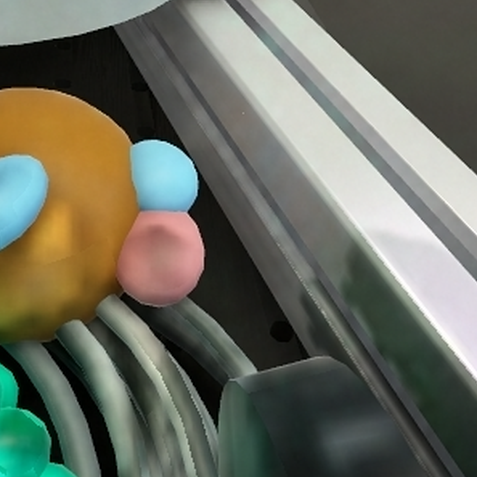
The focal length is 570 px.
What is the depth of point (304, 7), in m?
0.28
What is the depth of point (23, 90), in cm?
11.6
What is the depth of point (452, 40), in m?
0.31
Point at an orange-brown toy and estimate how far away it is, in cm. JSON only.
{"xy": [15, 225], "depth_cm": 8.5}
